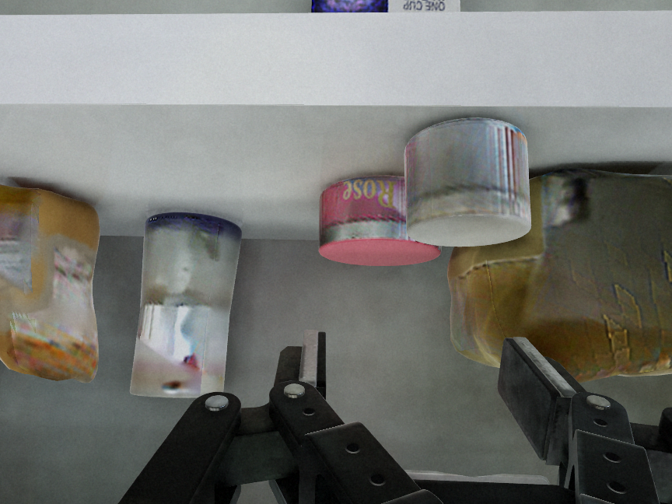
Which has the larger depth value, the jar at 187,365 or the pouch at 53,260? the jar
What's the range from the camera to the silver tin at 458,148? around 17.2 cm
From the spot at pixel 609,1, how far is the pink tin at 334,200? around 34.4 cm
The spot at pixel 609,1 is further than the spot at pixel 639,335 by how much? around 21.7 cm
